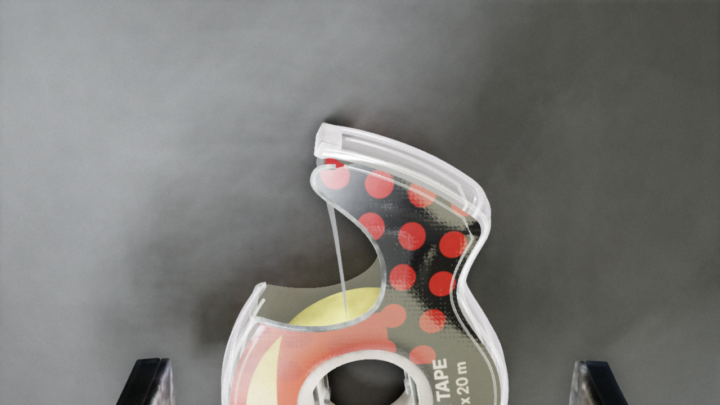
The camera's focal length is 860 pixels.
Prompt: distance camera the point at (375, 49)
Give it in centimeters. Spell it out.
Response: eighteen centimetres

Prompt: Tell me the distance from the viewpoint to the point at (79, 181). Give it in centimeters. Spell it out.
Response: nineteen centimetres

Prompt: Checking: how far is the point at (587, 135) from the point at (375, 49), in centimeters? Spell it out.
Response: five centimetres

